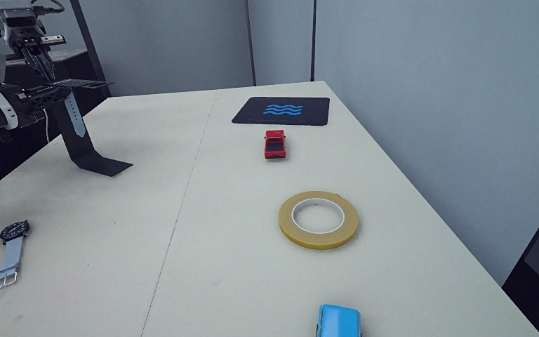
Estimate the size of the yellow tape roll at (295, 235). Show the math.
True size ≈ 11.4 cm
Opposite edges: (278, 220), (358, 220)
Apparent size = 358 - 278 = 80 px
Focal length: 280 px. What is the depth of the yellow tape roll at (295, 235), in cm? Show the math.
Depth = focal length × true size / apparent size = 280 × 11.4 / 80 = 39.9 cm
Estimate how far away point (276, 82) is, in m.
1.772
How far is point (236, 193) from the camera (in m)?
0.491
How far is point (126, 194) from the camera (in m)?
0.509
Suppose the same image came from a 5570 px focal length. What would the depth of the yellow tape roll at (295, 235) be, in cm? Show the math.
Depth = focal length × true size / apparent size = 5570 × 11.4 / 80 = 793.7 cm
